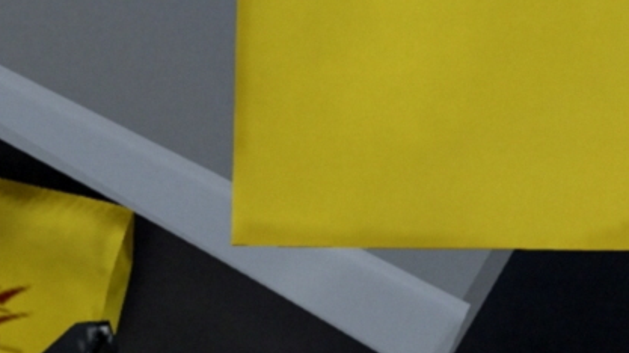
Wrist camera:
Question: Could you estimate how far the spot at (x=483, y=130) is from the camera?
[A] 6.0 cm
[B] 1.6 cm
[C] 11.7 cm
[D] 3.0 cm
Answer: C

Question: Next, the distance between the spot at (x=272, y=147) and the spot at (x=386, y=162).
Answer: 1.0 cm

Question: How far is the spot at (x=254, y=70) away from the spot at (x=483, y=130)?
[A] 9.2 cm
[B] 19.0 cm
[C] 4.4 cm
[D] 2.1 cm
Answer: D

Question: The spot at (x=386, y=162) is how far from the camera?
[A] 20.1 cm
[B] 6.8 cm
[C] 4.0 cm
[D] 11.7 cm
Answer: D

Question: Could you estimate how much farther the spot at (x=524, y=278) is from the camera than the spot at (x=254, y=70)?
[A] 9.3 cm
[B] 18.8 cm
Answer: B

